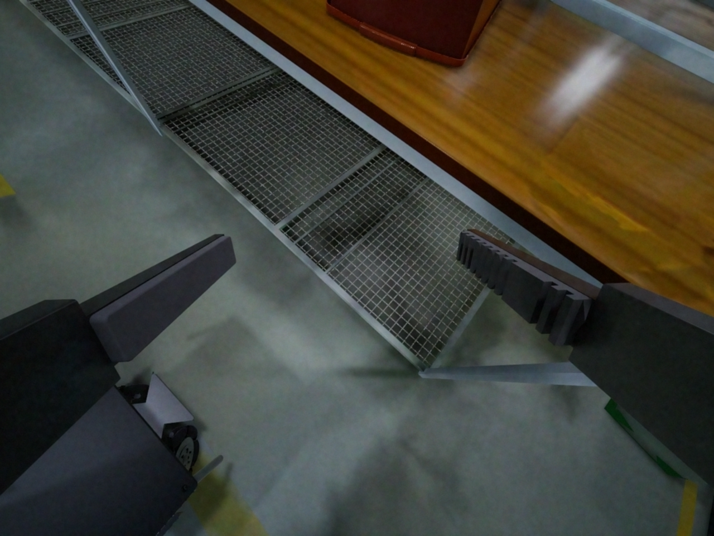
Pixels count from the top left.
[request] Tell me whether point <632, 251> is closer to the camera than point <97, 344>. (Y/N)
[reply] N
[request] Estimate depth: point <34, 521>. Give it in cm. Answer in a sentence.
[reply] The range from the camera to point <34, 521> is 46.5 centimetres.
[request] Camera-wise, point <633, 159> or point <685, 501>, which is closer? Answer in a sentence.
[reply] Between point <633, 159> and point <685, 501>, the lens is nearest to point <633, 159>.
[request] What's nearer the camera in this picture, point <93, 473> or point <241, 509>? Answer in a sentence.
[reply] Of the two, point <93, 473> and point <241, 509>, the one nearest the camera is point <93, 473>.
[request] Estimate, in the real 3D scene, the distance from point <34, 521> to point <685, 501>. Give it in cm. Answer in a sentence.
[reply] The vector from point <34, 521> to point <685, 501> has a length of 195.8 centimetres.
